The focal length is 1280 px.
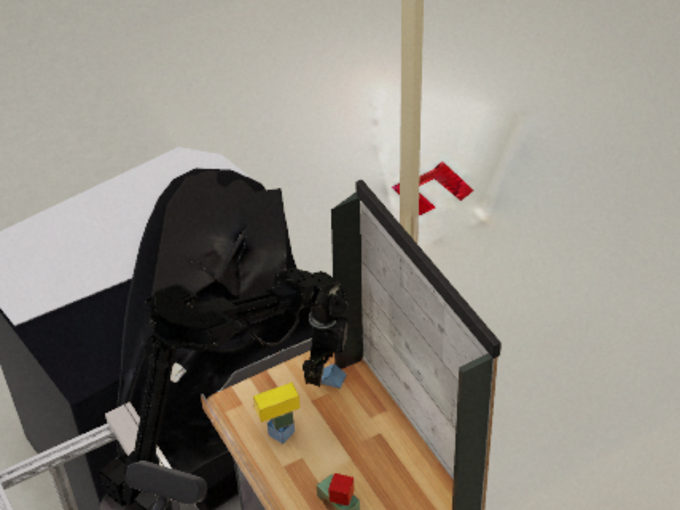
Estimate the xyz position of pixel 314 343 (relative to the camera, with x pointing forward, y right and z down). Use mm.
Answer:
(1846, -36, 127)

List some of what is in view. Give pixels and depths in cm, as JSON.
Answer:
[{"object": "yellow block", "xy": [263, 405], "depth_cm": 182.3}]

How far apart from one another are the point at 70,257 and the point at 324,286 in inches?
25.40

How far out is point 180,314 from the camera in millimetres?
1544

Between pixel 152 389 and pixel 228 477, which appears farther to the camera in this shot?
pixel 228 477

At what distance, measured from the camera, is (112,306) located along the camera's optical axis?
84.52 inches

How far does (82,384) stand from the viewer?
2.036 meters

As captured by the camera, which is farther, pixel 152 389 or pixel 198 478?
pixel 152 389

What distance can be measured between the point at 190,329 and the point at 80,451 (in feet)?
1.570

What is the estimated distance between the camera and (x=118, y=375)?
2.046 metres

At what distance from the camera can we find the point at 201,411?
2161 millimetres

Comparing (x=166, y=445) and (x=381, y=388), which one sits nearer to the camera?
(x=381, y=388)

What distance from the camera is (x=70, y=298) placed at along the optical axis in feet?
7.077

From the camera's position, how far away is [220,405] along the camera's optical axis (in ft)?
6.357

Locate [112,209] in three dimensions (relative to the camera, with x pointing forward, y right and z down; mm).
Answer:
(2302, -403, -81)

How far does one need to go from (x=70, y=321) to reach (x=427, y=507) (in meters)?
0.697

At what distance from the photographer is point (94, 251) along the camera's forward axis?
2232 mm

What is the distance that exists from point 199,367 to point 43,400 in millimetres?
295
